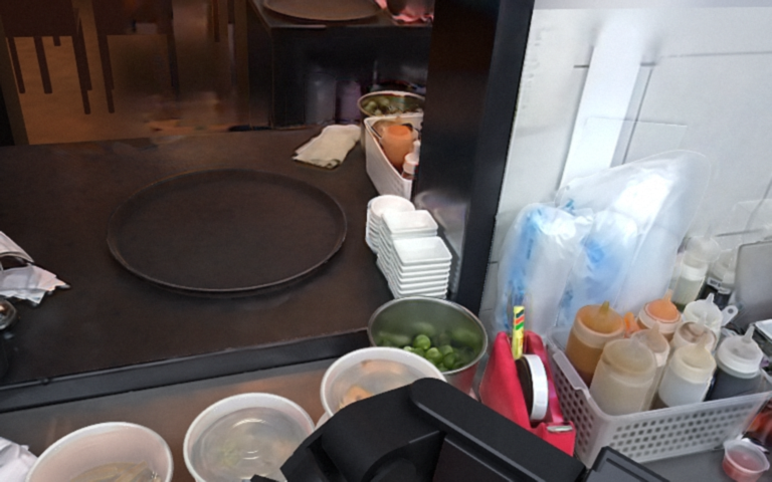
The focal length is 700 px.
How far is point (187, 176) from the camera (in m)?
1.321
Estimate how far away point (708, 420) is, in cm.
87.0
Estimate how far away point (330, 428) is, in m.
0.555
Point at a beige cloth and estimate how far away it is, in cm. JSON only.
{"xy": [339, 137], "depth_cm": 151.8}
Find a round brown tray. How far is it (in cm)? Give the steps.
Position in the image: (243, 217)
Endpoints: (106, 233), (345, 233)
Size in the image = 345 - 106 = 239 px
Physical size ≈ 39.7 cm
Depth = focal length · physical size / size in the image = 700 · 39.7 / 239 = 116.3 cm
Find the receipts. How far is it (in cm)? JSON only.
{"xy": [26, 281], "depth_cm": 100.2}
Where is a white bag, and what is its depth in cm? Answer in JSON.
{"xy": [651, 200], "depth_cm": 91.9}
